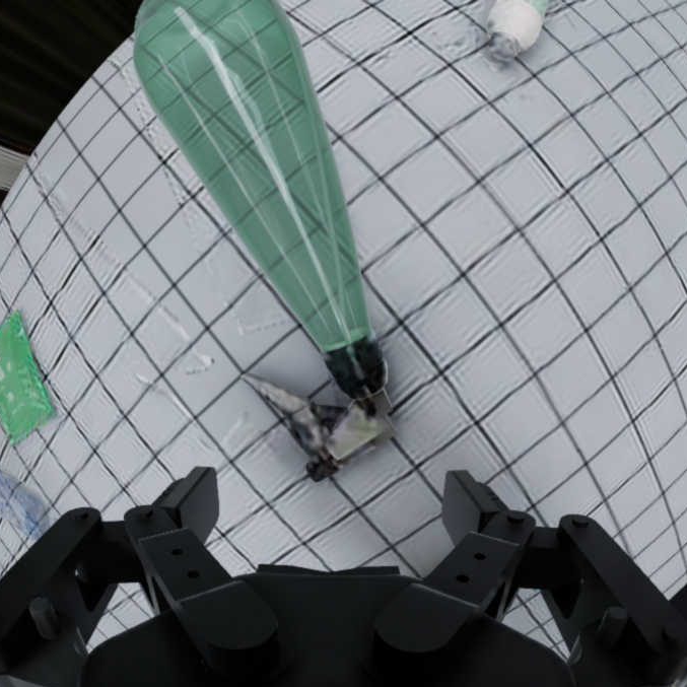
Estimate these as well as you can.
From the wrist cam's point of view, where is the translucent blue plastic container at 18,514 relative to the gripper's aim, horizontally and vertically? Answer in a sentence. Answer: Along its own axes, the gripper should go toward the translucent blue plastic container at 18,514 by 30.7 centimetres to the left and 10.7 centimetres down.
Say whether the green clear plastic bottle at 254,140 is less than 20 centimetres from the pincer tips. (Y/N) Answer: Y
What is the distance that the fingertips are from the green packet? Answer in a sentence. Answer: Right now, the green packet is 32.4 centimetres from the gripper tips.
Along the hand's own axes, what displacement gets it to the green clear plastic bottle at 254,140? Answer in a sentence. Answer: Move 3.5 centimetres to the left, 14.7 centimetres up and 2.9 centimetres forward.
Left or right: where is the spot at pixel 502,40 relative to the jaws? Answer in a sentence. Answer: The spot at pixel 502,40 is positioned to the gripper's right.
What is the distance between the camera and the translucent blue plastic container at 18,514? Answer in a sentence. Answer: The distance between the lens and the translucent blue plastic container at 18,514 is 28.3 centimetres.
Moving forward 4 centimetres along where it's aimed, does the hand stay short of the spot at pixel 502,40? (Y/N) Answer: Y
